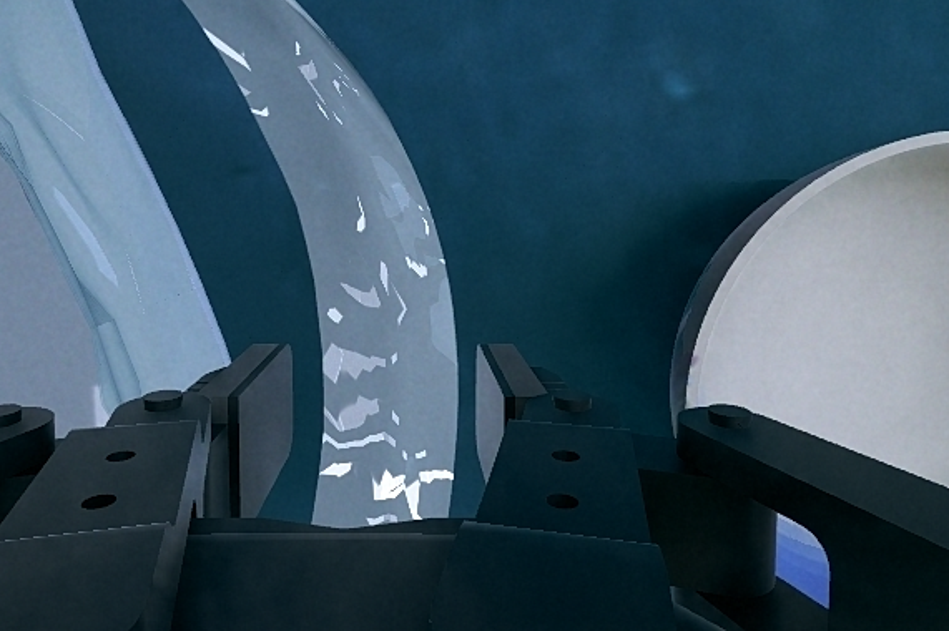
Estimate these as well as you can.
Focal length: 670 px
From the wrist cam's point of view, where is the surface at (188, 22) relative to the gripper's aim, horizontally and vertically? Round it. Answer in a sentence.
Move the gripper 6 cm left and 9 cm up.
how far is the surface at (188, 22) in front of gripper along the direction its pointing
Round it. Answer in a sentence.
The surface at (188, 22) is 7 cm ahead.
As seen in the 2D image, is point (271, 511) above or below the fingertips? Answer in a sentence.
In the 2D image, point (271, 511) is below the fingertips.
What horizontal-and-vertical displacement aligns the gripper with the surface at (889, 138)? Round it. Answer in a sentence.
The offset is 14 cm right and 6 cm up.
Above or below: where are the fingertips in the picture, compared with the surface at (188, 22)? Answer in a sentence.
The fingertips appear below the surface at (188, 22) in the picture.
